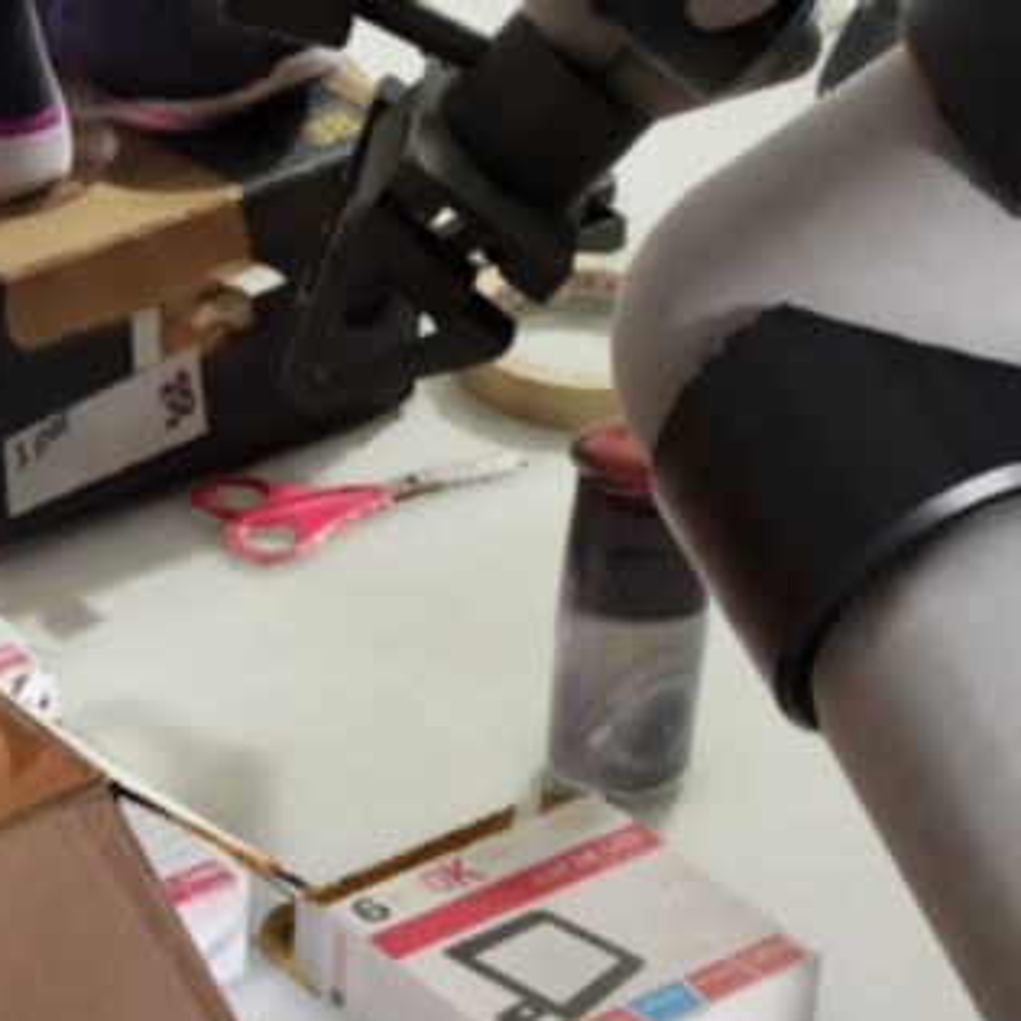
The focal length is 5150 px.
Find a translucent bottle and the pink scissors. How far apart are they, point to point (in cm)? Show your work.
Translucent bottle: at (649, 708), depth ≈ 163.2 cm
Pink scissors: at (312, 513), depth ≈ 178.9 cm
Gap in the image plane ≈ 11.7 cm
Depth gap = 178.9 − 163.2 = 15.7 cm
Straight-line distance = √(gap in the image plane² + depth gap²) = √(11.7² + 15.7²) = 19.6 cm
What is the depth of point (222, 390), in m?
1.793
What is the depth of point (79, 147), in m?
1.782
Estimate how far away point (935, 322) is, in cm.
101.6
